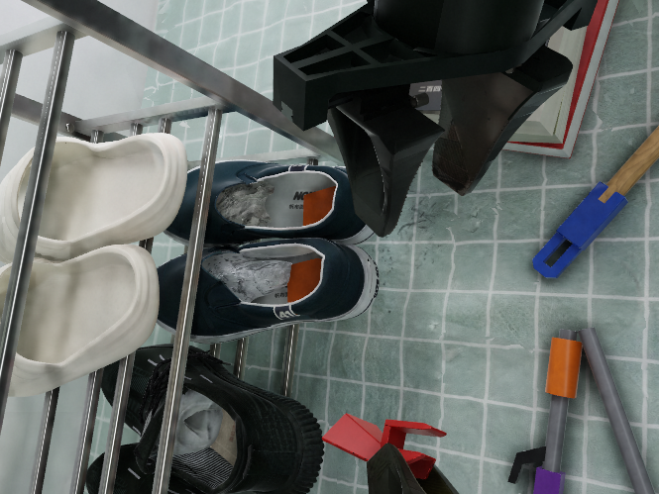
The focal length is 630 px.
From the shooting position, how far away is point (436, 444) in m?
0.575

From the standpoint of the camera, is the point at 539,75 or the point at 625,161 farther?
the point at 625,161

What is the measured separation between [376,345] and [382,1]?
438 mm

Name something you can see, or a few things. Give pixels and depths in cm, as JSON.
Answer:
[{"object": "metal shoe rack", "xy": [56, 32], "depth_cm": 38.5}, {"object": "heel guide", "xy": [362, 437], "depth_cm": 40.6}, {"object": "navy canvas shoe", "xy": [236, 293], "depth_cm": 58.8}]

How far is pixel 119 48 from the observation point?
15.31 inches

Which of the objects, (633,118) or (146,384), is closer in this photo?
(633,118)

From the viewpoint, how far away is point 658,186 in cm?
52.1

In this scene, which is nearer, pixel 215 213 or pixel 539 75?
pixel 539 75

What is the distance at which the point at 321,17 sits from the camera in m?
0.748

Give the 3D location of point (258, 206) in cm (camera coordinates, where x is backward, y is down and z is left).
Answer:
(-60.4, -4.0, 7.0)

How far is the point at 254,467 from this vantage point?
50.0cm

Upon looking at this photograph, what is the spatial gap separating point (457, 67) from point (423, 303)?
0.405 metres

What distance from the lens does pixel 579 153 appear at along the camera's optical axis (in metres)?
0.559

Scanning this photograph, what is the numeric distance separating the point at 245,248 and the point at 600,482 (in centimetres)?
33.4

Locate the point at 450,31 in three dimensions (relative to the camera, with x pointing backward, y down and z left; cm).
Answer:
(-20.8, -7.0, -3.9)

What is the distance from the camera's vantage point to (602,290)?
0.527 metres

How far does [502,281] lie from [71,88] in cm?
60.1

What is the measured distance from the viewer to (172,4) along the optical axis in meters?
0.915
